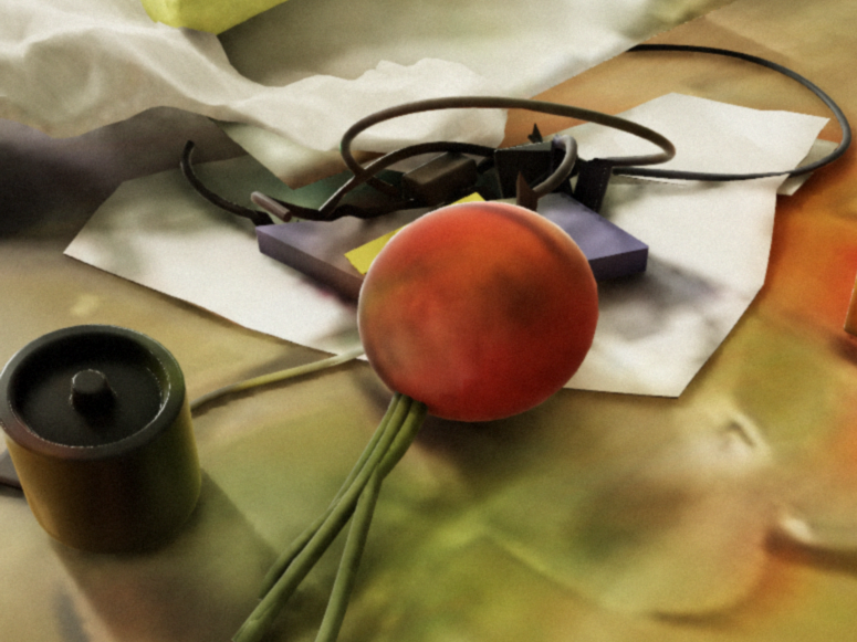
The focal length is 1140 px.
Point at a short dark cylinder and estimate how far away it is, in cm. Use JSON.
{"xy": [59, 427], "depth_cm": 34.2}
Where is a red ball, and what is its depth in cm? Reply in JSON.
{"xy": [435, 316], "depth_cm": 36.6}
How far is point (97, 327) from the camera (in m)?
0.362
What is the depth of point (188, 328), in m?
0.444
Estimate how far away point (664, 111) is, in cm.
55.6
